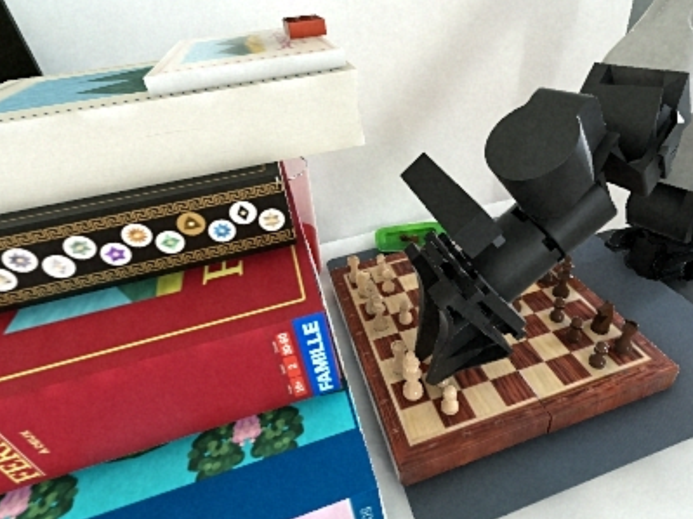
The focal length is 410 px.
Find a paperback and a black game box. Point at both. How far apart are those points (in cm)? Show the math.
Paperback: pixel (183, 65), depth: about 23.7 cm
Black game box: pixel (181, 240), depth: about 23.6 cm
Difference in the image plane: about 10.1 cm
Depth difference = 23.7 - 23.6 = 0.1 cm
Total distance = sqrt(difference in the image plane^2 + depth difference^2) = sqrt(10.1^2 + 0.1^2) = 10.1 cm
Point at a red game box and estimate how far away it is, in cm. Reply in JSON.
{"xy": [157, 349], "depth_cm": 19.7}
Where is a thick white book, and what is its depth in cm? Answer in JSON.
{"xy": [153, 134], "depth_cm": 21.9}
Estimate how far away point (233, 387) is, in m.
0.22
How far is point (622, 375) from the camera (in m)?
0.39
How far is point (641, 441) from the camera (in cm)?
36.1
